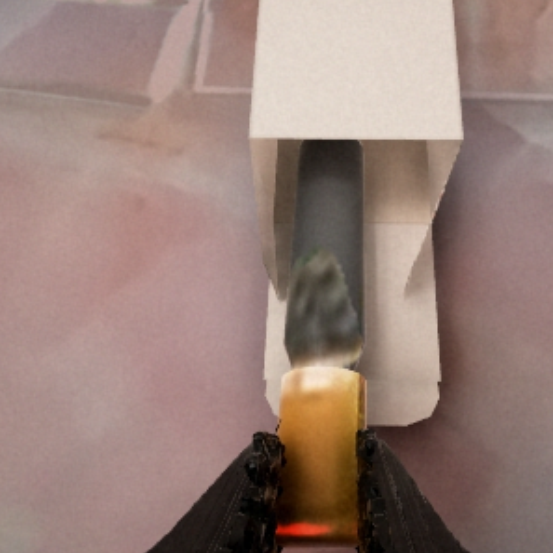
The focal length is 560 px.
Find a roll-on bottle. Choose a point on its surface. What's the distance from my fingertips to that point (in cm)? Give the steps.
Where the fingertips would meet: pixel (319, 464), depth ≈ 9.6 cm
Roll-on bottle: pixel (323, 188), depth ≈ 12.3 cm
Forward = object depth − fingertip depth = 12.3 − 9.6 = 2.7 cm
Right of the fingertips ≈ 0.0 cm
Down from the fingertips ≈ -5.0 cm
Straight-line distance = √(forward² + right² + down²) = √(2.7² + 0.0² + (-5.0)²) = 5.7 cm
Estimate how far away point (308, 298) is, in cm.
10.9
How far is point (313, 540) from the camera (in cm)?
8.7
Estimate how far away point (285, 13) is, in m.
0.116
